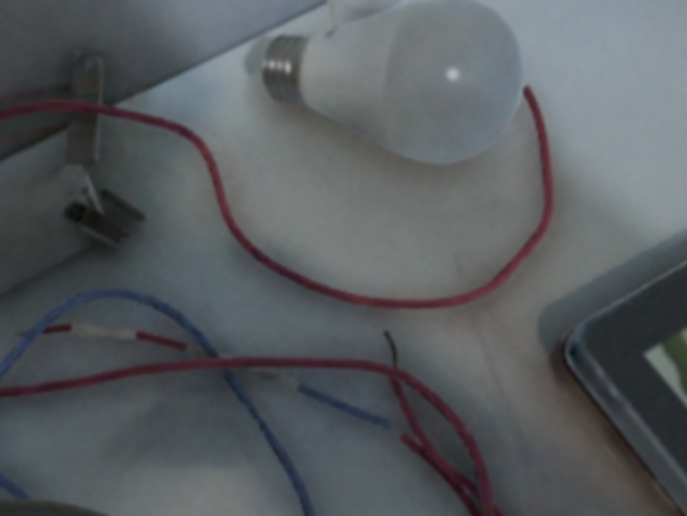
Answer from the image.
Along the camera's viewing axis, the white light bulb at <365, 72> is 0.25 meters out.
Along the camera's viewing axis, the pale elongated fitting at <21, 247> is 0.23 meters out.
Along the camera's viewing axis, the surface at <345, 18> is 0.29 meters out.
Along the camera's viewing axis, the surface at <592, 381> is 0.22 meters out.
